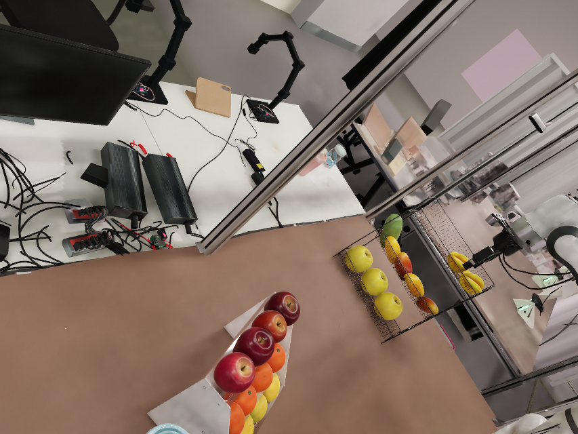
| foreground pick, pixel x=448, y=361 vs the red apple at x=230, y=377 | the red apple at x=230, y=377 |
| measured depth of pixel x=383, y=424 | 1.55 meters |
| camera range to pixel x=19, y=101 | 0.87 meters |
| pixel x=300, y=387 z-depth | 1.37 meters |
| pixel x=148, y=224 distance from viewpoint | 1.32 meters |
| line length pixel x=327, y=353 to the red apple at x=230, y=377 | 0.72 meters |
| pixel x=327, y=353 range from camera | 1.55 meters |
